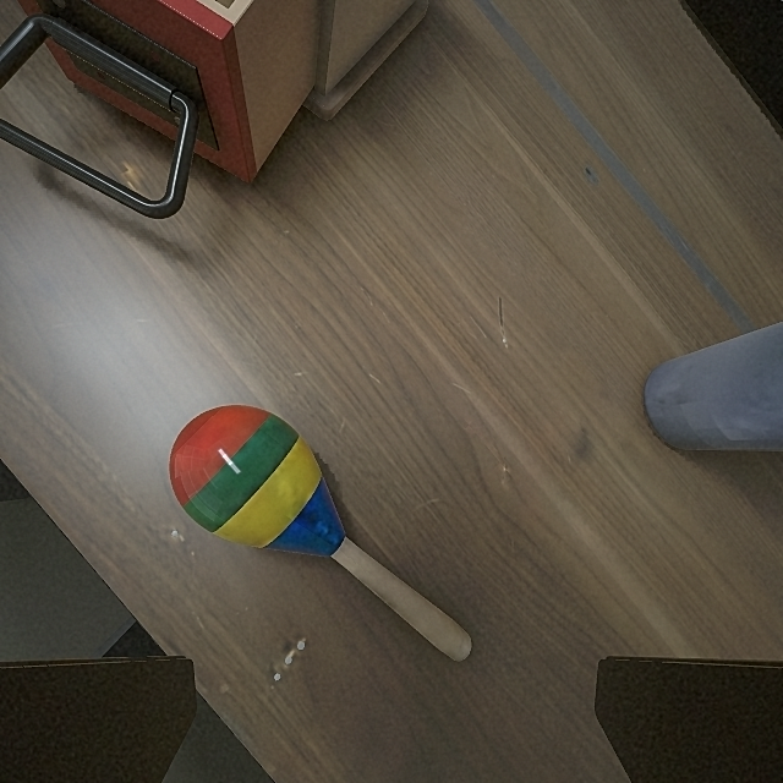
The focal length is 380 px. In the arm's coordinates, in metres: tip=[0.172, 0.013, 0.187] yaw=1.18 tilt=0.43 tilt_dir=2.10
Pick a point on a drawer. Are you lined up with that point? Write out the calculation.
Drawer: at (240, 69)
Where the gripper would land: (325, 550)
Gap right in the image ≈ -0.050 m
Gap up in the image ≈ 0.215 m
Image right, in the arm's axes = (cos(yaw), sin(yaw)) = (cos(1.18), sin(1.18)) = (0.381, 0.925)
Image up, in the arm's axes = (-sin(yaw), cos(yaw)) = (-0.925, 0.381)
Move = gap right × image right + gap up × image up = -0.050 × (0.381, 0.925) + 0.215 × (-0.925, 0.381) = (-0.218, 0.036) m
Target = tip + move = (0.172, 0.013) + (-0.218, 0.036) = (-0.046, 0.049) m
Distance to move = √((-0.218)² + 0.036²) = 0.221 m
Lined up (within 0.02 m)? 0.221 ≥ 0.02, so no
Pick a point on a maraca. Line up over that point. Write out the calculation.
Maraca: at (279, 480)
Where the gripper would land: (325, 550)
Gap right in the image ≈ -0.024 m
Gap up in the image ≈ 0.034 m
Image right, in the arm's axes = (cos(yaw), sin(yaw)) = (cos(1.18), sin(1.18)) = (0.381, 0.925)
Image up, in the arm's axes = (-sin(yaw), cos(yaw)) = (-0.925, 0.381)
Move = gap right × image right + gap up × image up = -0.024 × (0.381, 0.925) + 0.034 × (-0.925, 0.381) = (-0.041, -0.009) m
Target = tip + move = (0.172, 0.013) + (-0.041, -0.009) = (0.131, 0.004) m
Distance to move = √((-0.041)² + (-0.009)²) = 0.042 m
Lined up before moving (within 0.02 m)? 0.042 ≥ 0.02, so no
